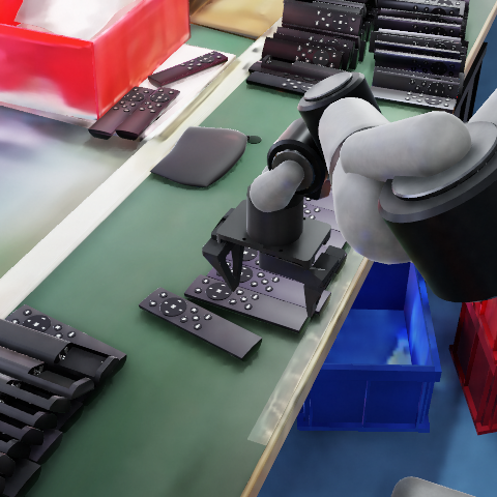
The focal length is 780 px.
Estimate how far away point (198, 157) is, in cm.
127.8
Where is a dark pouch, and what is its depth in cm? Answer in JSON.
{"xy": [214, 158], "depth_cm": 128.0}
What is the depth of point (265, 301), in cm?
102.4
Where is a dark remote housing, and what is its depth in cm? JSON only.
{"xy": [244, 301], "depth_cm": 102.1}
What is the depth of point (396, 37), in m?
1.545
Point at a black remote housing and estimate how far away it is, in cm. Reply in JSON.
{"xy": [81, 357], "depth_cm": 92.5}
